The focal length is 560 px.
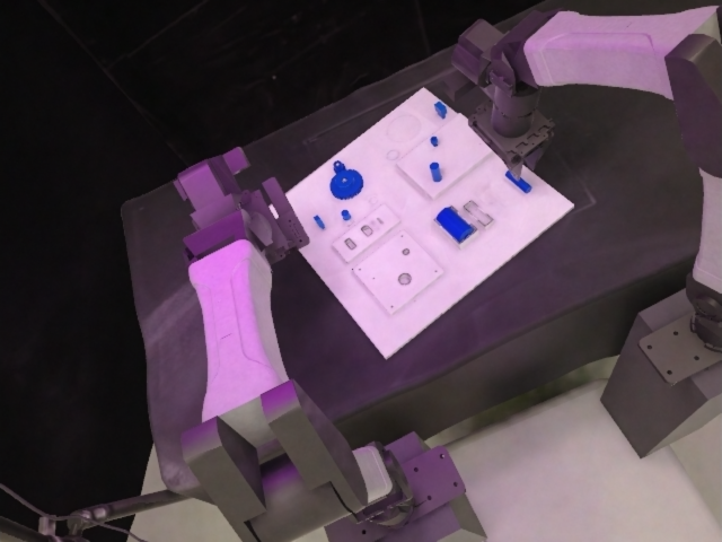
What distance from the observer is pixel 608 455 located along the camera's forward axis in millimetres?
1180

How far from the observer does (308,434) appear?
1.255ft

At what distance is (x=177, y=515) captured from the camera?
5.271 feet

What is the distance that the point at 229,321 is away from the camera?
1.490 ft

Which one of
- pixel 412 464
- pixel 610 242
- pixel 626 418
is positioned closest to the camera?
pixel 412 464

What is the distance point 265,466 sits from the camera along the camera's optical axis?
42.7 centimetres

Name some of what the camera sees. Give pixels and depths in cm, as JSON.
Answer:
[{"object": "large blue round gear", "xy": [348, 193], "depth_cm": 99.5}, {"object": "large blue cylinder", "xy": [449, 218], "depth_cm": 89.0}]

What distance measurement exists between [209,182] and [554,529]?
1011mm

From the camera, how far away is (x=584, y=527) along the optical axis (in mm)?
1134

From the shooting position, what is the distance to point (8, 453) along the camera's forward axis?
1.275 metres

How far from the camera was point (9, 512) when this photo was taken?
50.14 inches

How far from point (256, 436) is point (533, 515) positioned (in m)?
0.948

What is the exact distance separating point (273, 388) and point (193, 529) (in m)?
1.415

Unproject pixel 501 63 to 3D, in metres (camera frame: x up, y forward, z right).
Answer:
(0.236, 0.632, 0.160)

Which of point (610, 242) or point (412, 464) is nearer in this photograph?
point (412, 464)

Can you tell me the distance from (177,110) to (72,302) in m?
0.571

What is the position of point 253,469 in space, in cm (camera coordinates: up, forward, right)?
(-14.6, 41.0, -8.0)

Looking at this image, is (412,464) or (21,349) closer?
(412,464)
